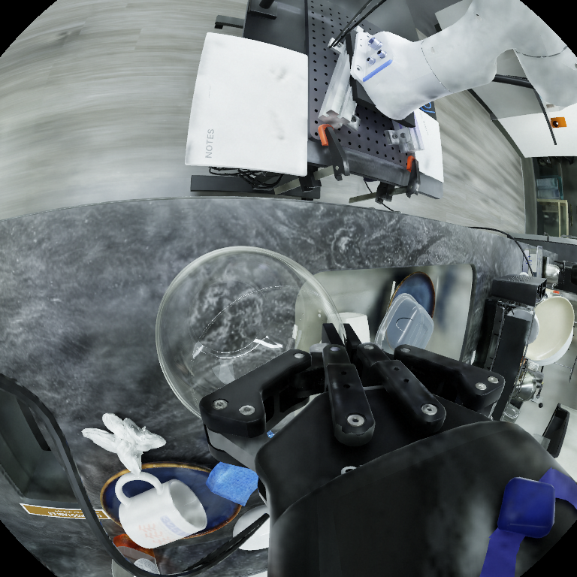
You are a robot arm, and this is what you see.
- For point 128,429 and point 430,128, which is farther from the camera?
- Point 430,128 is the more distant one.
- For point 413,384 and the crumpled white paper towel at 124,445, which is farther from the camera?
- The crumpled white paper towel at 124,445 is the more distant one.
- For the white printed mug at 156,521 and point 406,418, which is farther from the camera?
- The white printed mug at 156,521 is the more distant one.
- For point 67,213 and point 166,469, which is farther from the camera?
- Point 166,469 is the more distant one.
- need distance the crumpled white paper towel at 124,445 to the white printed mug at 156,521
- It's about 10.8 centimetres.
